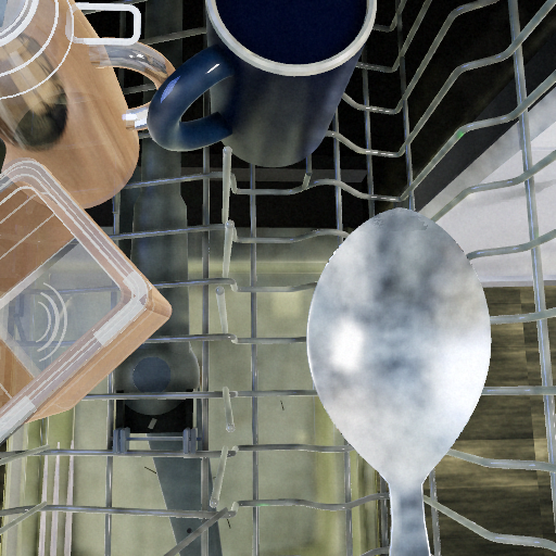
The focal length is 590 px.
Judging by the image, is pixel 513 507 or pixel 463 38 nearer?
pixel 463 38

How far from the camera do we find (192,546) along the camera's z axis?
381 mm

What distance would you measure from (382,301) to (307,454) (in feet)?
1.96

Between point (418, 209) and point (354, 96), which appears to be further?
point (354, 96)

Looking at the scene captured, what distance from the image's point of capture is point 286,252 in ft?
2.31

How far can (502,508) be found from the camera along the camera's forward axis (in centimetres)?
95.5

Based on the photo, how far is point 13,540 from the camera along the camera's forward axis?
2.038 ft

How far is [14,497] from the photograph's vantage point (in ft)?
2.06

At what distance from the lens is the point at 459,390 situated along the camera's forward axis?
0.14m

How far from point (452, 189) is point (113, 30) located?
549 mm

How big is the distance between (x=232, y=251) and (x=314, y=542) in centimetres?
35.0

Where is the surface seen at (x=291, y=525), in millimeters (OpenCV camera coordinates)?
(16, 286, 687)

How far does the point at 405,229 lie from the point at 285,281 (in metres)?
0.58

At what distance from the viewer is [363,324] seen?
14.2 cm

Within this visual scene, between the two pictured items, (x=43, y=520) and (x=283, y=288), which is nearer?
(x=283, y=288)

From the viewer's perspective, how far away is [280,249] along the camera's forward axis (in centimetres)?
70.4

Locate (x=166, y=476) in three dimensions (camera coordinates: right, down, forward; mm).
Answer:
(-73, 129, 386)
